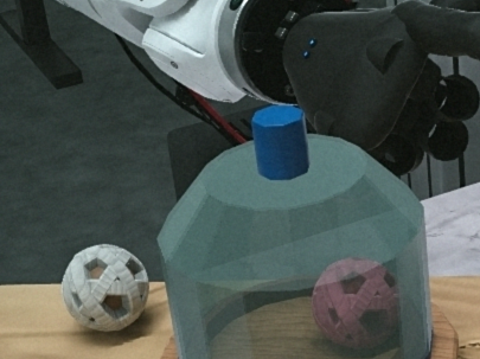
How broad is the white ball located at <100, 288>?

~4.1cm

For my depth test, please say which of the white ball located at <100, 288> and the dome located at <304, 302> is the farther object.

The white ball

